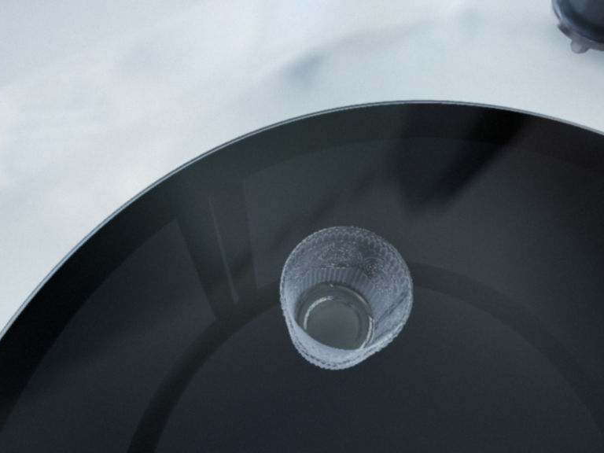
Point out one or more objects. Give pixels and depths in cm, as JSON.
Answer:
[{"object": "clear glass", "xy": [359, 285], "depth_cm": 35.7}]

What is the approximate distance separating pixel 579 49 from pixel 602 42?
0.05 metres

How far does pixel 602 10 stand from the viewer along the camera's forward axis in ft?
3.23

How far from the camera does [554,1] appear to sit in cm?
107.6

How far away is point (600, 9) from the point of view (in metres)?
0.99

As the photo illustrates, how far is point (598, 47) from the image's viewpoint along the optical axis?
1034 millimetres

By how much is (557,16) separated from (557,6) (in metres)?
0.06

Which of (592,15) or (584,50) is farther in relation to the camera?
(584,50)

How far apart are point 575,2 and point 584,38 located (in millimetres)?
81

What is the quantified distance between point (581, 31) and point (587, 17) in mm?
35

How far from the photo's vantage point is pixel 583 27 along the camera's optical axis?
103.8cm

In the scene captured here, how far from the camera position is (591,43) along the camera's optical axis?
3.381 feet

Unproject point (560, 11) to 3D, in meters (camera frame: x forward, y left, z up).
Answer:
(1.084, -0.596, 0.494)

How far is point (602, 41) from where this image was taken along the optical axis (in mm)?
1042

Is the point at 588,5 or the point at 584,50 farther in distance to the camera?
the point at 584,50

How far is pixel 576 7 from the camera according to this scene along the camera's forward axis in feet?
3.37

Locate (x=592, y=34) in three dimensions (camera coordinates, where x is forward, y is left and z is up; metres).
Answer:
(1.037, -0.642, 0.421)
